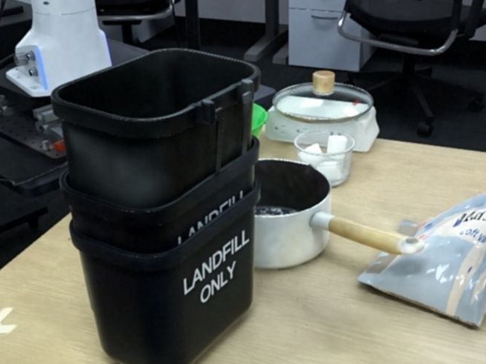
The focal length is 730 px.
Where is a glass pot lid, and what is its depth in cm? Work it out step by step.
Pixel: (324, 94)
Opposite edges: (273, 97), (372, 97)
Span in the image = 372 - 273 = 99 px
Actual span ≈ 16.7 cm
Distance = focal length · actual span / span in the image = 730 · 16.7 / 99 = 123.1 cm
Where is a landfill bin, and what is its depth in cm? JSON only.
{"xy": [165, 229], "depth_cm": 63.7}
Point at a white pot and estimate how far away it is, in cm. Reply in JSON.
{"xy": [285, 218], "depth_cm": 87.5}
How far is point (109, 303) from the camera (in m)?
0.703
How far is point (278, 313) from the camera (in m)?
0.841
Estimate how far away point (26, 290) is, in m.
0.891
